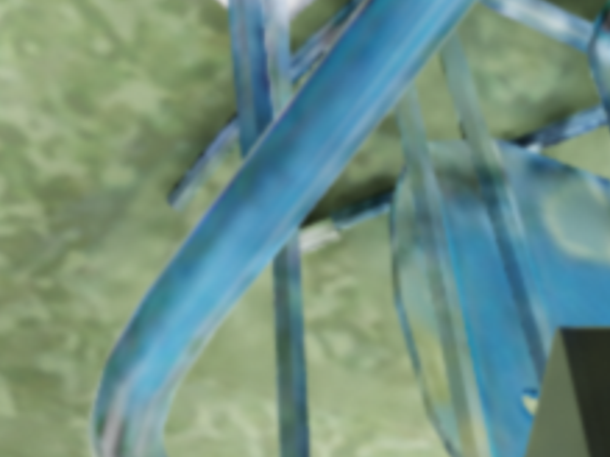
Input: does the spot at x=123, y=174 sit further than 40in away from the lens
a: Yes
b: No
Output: b
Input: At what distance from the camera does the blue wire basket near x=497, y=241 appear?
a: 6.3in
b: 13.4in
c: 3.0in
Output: b
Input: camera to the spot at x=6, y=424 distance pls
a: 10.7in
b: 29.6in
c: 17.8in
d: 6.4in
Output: c
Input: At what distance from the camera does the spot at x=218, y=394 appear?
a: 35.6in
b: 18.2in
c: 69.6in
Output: b
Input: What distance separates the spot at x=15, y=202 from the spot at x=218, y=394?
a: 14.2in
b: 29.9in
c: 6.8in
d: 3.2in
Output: d
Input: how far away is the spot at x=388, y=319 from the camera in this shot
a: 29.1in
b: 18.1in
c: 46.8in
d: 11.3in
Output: b
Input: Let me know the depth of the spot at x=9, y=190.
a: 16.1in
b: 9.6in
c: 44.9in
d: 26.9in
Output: a
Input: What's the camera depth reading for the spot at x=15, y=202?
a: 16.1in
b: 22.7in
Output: a
